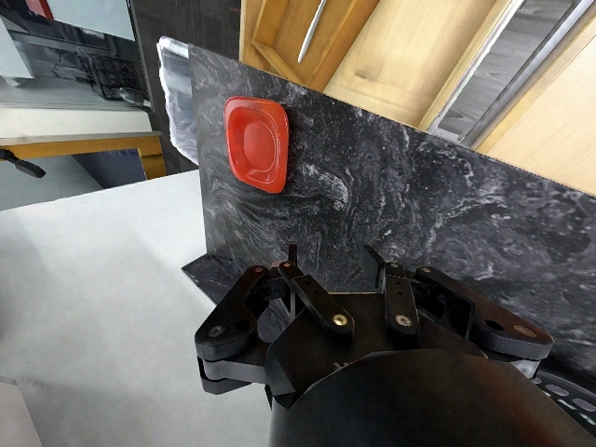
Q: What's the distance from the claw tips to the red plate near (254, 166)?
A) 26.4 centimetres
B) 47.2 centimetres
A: A
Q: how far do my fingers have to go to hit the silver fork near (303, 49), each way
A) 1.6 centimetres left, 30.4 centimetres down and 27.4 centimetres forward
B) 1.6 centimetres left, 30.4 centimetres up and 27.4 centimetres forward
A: B
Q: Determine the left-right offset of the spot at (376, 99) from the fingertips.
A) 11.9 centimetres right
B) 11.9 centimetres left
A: A
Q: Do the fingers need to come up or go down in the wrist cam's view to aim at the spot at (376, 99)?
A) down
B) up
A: B
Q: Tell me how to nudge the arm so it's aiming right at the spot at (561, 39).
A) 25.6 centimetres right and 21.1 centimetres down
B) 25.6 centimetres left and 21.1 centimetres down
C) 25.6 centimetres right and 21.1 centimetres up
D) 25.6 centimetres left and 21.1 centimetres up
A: C
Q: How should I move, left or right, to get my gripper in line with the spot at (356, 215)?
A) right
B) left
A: A
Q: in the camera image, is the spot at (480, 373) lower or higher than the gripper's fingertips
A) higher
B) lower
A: B
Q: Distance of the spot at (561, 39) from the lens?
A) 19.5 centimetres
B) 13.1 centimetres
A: A
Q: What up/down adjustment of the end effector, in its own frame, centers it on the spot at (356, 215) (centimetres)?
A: 0.8 centimetres up
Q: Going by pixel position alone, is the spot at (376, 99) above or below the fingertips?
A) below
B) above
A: B
